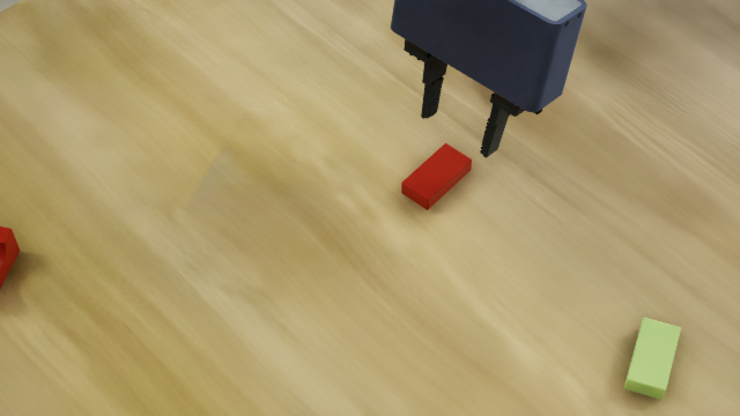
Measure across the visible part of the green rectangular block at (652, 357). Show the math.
Physical size ~ 3.0 cm
Edges: (633, 353), (672, 363)
Apparent size = sqrt((672 - 633)**2 + (363 - 353)**2) = 40 px
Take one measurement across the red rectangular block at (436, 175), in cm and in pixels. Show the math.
Physical size ~ 3.2 cm
Edges: (424, 162), (449, 190)
Apparent size = sqrt((449 - 424)**2 + (190 - 162)**2) = 38 px
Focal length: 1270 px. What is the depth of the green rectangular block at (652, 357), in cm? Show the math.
Depth = focal length * physical size / apparent size = 1270 * 3.0 / 40 = 95.2 cm
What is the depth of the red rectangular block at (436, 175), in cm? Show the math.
Depth = focal length * physical size / apparent size = 1270 * 3.2 / 38 = 106.9 cm
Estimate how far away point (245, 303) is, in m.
1.022
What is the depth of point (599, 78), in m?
1.170
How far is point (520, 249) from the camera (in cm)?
105.1
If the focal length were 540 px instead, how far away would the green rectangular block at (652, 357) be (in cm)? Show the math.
Depth = focal length * physical size / apparent size = 540 * 3.0 / 40 = 40.5 cm
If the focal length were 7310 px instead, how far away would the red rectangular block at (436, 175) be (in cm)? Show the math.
Depth = focal length * physical size / apparent size = 7310 * 3.2 / 38 = 615.6 cm
